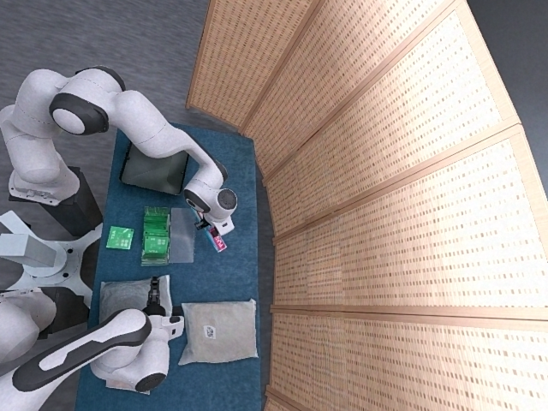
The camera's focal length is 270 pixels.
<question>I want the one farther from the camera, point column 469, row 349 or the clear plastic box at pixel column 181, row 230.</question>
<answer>The clear plastic box at pixel column 181, row 230.</answer>
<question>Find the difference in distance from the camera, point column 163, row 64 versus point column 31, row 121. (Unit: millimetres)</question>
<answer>1637 mm.</answer>
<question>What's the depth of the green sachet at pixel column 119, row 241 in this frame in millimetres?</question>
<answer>1156 mm.</answer>
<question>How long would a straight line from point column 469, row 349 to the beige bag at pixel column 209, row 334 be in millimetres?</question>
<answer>924 mm.</answer>
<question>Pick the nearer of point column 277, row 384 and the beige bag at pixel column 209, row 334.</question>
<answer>The beige bag at pixel column 209, row 334.</answer>
